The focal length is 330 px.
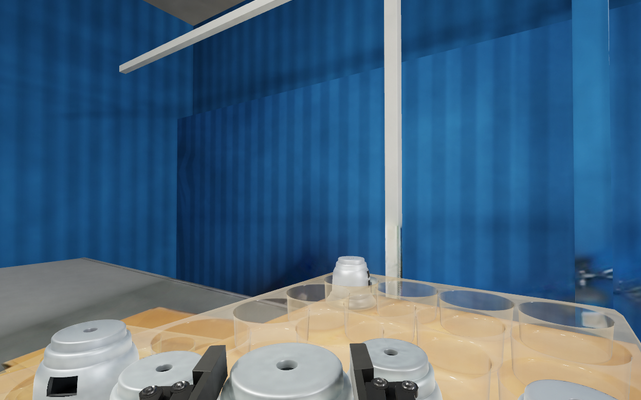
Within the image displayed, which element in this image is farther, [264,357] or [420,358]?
[420,358]

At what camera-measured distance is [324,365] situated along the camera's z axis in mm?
144

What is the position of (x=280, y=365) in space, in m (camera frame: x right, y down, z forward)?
(-0.018, 0.076, 0.148)

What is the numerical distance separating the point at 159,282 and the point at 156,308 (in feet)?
2.013

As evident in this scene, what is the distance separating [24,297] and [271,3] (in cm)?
171.0

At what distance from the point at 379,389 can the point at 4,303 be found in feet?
6.243

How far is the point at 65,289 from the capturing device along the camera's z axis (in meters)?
1.616

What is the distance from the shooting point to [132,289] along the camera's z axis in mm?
1618

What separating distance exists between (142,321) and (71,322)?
1.036 feet

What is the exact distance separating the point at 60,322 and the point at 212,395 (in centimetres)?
142.4

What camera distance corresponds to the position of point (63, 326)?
3.748 ft

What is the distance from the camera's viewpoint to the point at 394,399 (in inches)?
4.58

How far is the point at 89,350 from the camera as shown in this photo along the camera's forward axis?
0.243 m

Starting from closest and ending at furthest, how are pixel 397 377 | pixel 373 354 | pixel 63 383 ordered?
pixel 397 377 → pixel 373 354 → pixel 63 383

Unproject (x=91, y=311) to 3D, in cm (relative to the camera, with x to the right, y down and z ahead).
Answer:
(-90.8, 44.3, 129.6)

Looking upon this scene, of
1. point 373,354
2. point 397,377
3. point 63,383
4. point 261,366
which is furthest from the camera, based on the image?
point 63,383

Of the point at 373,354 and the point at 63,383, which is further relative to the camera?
the point at 63,383

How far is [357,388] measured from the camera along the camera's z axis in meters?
0.117

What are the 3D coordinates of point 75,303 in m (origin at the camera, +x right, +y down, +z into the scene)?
(-1.041, 0.443, 1.392)

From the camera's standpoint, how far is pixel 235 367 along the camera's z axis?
0.142m

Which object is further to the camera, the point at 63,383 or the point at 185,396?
the point at 63,383

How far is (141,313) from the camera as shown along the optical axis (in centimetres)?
115.7

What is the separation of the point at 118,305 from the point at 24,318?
29.9 cm
